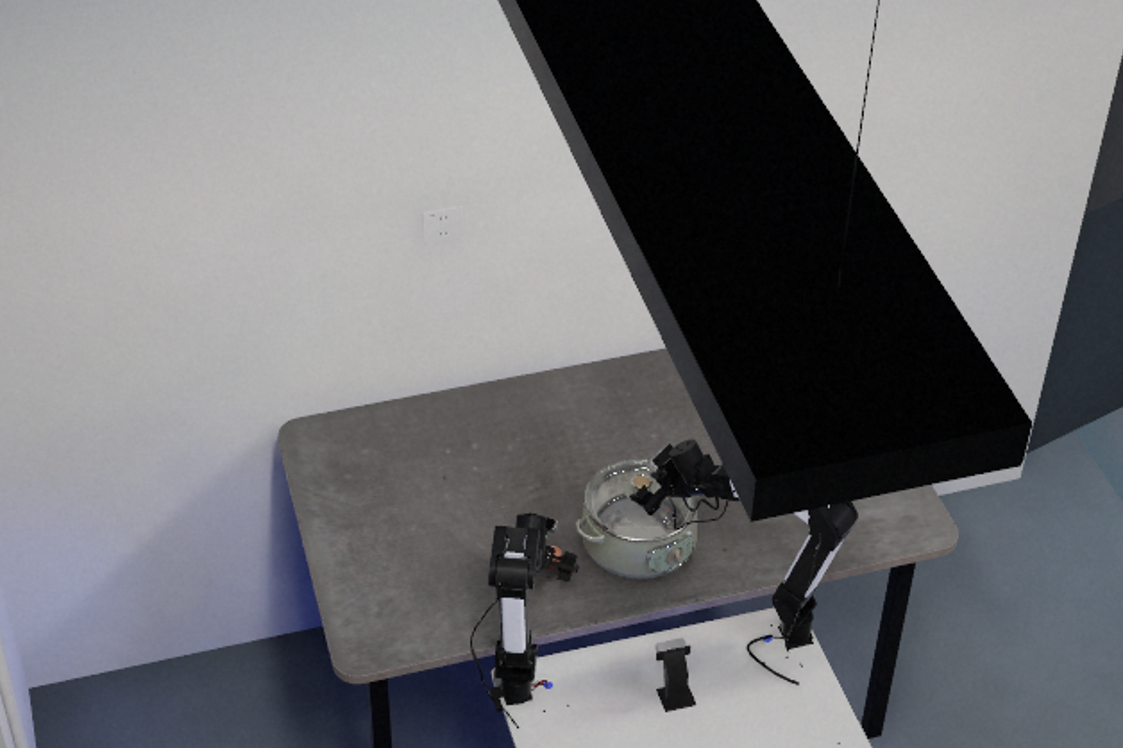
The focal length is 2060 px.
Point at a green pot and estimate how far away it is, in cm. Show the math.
Location: (680, 546)
Edge pixels: (583, 537), (689, 554)
Size in the image = √((689 − 583)² + (554 − 537)²) = 107 px
Real size ≈ 23.2 cm
Depth = focal length × real size ÷ size in the image = 2060 × 23.2 ÷ 107 = 446.7 cm
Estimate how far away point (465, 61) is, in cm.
420.2
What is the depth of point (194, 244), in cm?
432.0
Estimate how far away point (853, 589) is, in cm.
534.5
